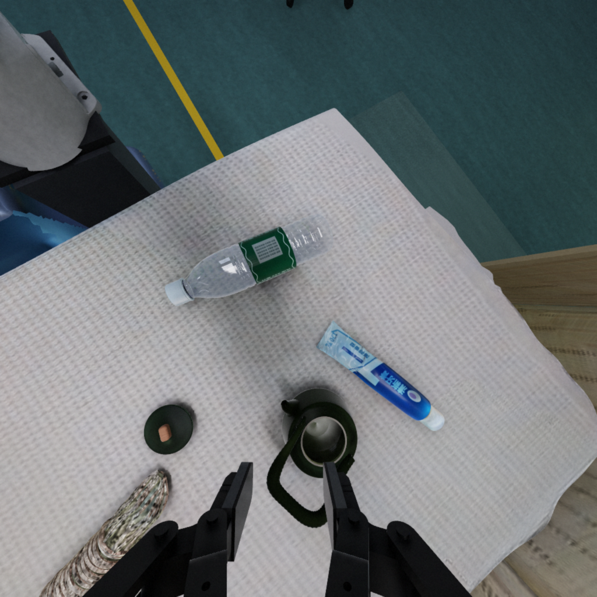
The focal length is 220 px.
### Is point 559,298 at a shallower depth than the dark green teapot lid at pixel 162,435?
No.

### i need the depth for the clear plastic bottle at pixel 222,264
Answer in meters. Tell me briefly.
Somewhere near 0.273m.

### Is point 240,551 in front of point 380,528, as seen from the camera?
No.

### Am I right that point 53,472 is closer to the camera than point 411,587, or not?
No.

